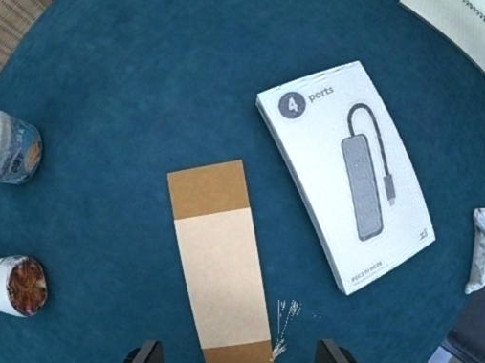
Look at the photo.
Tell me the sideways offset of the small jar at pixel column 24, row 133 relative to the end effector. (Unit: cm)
Left 21.4 cm
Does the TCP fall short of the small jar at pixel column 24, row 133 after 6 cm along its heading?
Yes
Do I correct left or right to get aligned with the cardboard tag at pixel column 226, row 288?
Left
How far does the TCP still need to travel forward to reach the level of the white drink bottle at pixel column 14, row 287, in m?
Around 0.055 m
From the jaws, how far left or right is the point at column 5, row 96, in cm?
Left 31.0 cm
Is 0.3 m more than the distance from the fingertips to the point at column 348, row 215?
Yes
